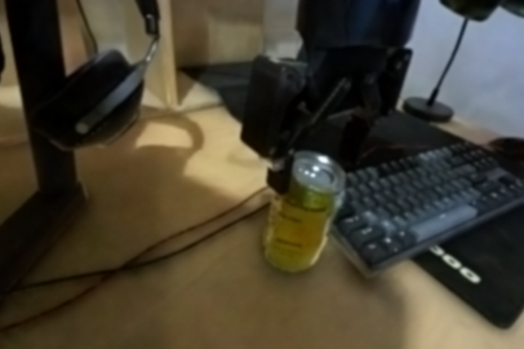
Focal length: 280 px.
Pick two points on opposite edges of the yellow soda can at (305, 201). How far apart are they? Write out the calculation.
Real size ~ 12.2 cm
Edge pixels: (277, 267), (325, 156)
Size in the image = sqrt((325 - 277)**2 + (267 - 156)**2) = 121 px
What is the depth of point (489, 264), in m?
0.33
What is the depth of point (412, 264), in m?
0.32
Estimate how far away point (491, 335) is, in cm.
26.5
